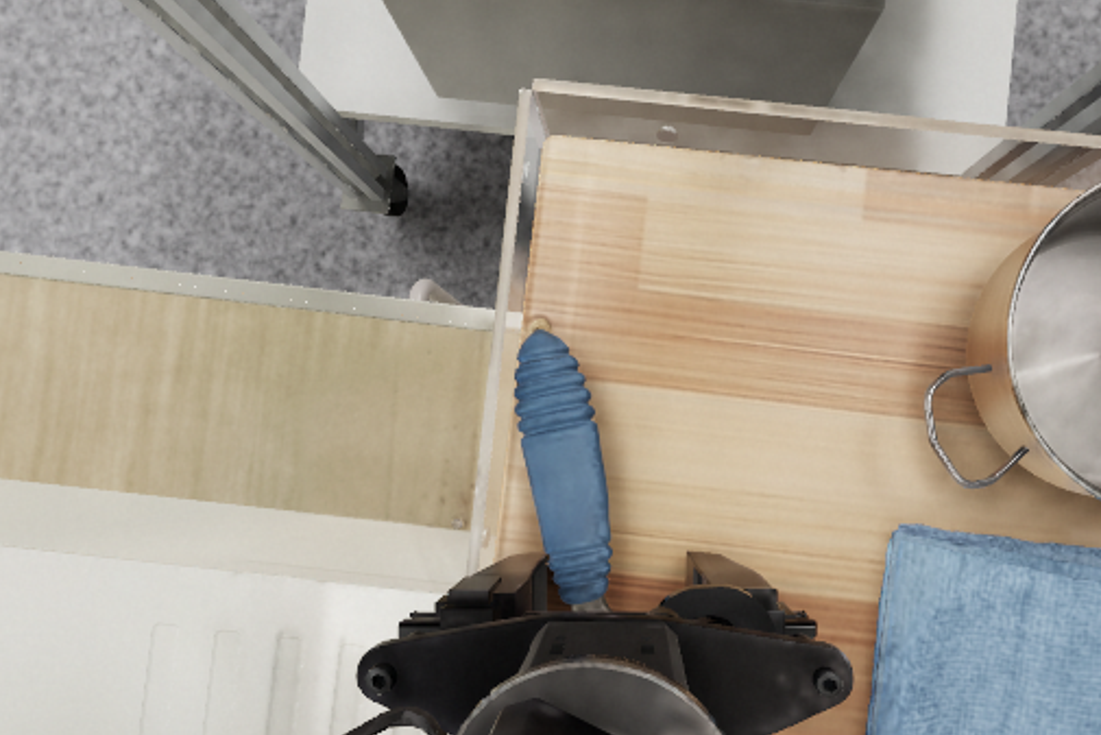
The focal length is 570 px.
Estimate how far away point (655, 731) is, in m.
0.07
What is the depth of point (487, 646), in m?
0.12
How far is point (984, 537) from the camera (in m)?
0.18
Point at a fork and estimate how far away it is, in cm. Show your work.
Position in the image: (559, 478)
Edges: (527, 479), (603, 463)
Size in the image = √((603 - 527)² + (479 - 463)²) = 78 px
True size ≈ 2.3 cm
Depth = focal length · true size / size in the image = 570 · 2.3 / 78 = 16.8 cm
